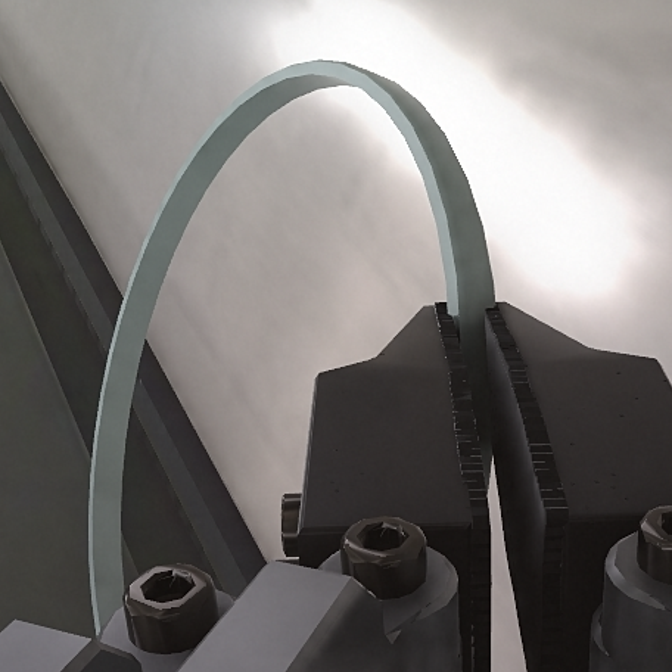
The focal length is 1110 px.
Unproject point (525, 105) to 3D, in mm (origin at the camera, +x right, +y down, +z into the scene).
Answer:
(36, -44, 211)

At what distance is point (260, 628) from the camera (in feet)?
0.175

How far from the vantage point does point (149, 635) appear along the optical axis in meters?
0.062

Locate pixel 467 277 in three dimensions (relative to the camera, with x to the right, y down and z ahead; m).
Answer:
(0.015, -0.007, 0.124)

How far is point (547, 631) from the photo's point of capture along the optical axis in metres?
0.080

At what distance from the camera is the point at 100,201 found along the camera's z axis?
39.8cm

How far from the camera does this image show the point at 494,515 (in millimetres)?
200

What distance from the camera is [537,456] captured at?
0.272 ft

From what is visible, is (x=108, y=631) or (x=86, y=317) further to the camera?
(x=86, y=317)

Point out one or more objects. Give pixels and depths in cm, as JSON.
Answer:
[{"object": "loose ring", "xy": [103, 550], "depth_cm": 20.4}]

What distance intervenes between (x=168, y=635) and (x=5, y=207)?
1.499 feet

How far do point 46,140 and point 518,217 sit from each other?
0.304m

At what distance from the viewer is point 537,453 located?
8.4 centimetres

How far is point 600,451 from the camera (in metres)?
0.084

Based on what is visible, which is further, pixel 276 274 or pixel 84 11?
pixel 84 11

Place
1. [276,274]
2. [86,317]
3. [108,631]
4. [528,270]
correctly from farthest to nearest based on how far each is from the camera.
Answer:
[86,317], [276,274], [528,270], [108,631]

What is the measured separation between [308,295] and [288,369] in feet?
0.062

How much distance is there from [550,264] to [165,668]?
0.485ft
